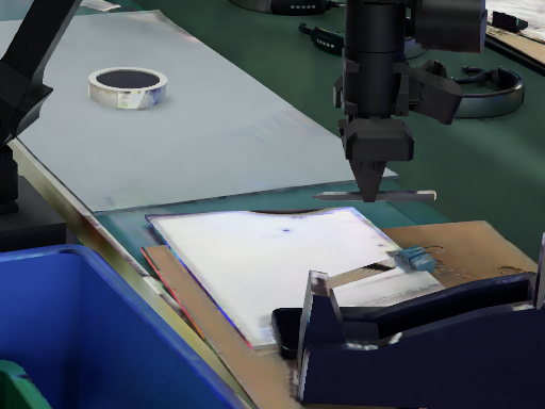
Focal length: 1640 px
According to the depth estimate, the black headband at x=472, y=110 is two hundred six centimetres from the camera.
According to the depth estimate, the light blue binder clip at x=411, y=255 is one hundred fifty-nine centimetres from the camera.
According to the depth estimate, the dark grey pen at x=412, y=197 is one hundred sixty centimetres from the camera.
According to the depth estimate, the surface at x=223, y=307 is one hundred forty-seven centimetres from the camera.
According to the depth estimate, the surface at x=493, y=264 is one hundred sixty-one centimetres from the camera.
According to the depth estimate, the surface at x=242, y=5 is two hundred forty-nine centimetres from the camera.
